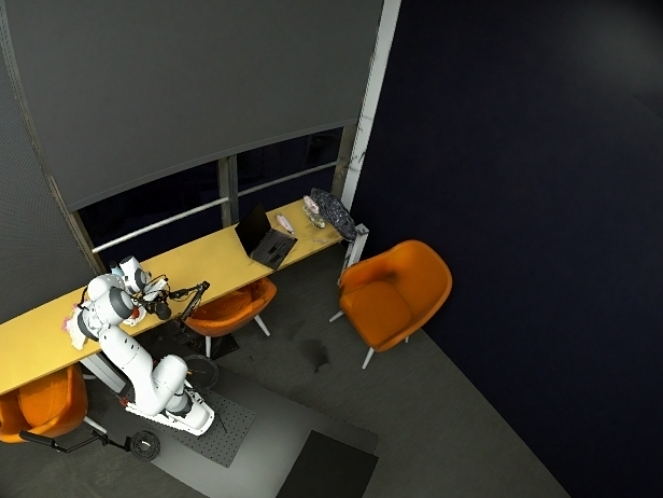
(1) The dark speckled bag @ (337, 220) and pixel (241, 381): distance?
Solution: 116cm
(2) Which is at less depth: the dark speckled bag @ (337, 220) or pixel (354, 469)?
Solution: pixel (354, 469)
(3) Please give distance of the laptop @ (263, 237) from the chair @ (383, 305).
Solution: 96cm
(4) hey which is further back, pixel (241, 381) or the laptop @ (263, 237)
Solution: the laptop @ (263, 237)
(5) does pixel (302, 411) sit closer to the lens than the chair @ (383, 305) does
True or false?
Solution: true
